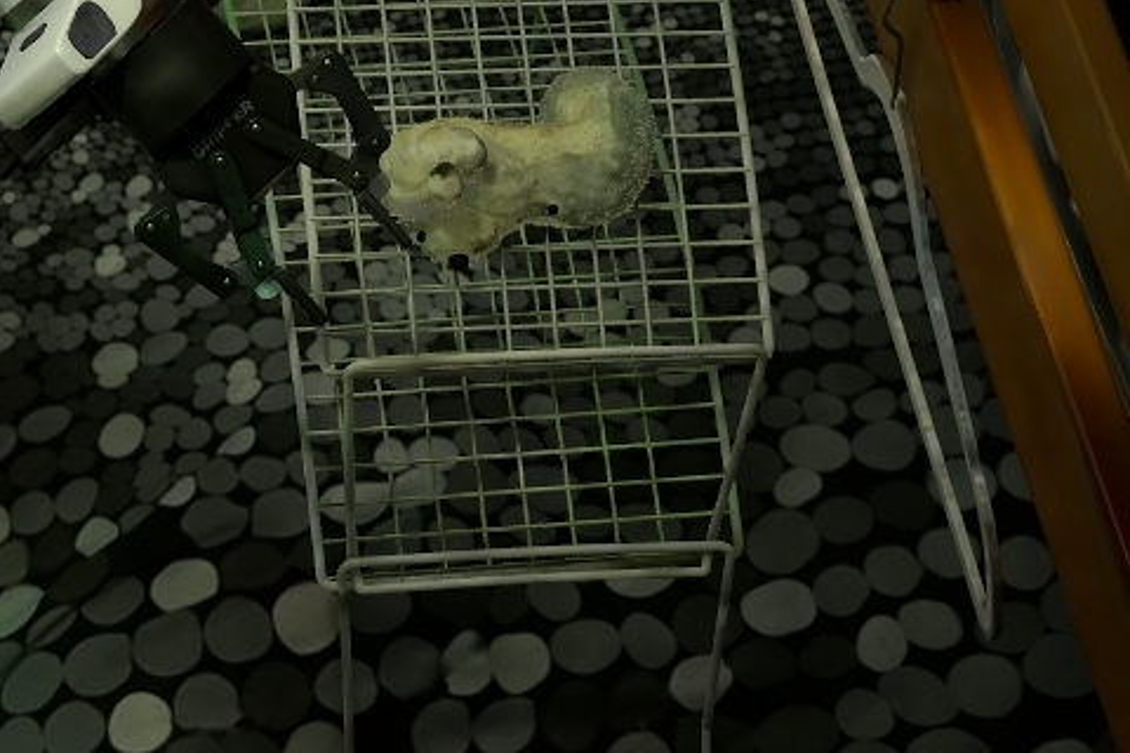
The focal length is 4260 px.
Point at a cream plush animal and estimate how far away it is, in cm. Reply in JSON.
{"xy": [481, 201], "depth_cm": 232.3}
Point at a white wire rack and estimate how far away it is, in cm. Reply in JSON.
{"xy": [431, 361], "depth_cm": 230.2}
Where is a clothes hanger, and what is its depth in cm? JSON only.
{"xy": [898, 111], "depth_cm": 203.0}
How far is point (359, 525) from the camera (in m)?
2.661
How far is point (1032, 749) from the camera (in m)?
2.575
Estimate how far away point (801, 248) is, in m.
2.842
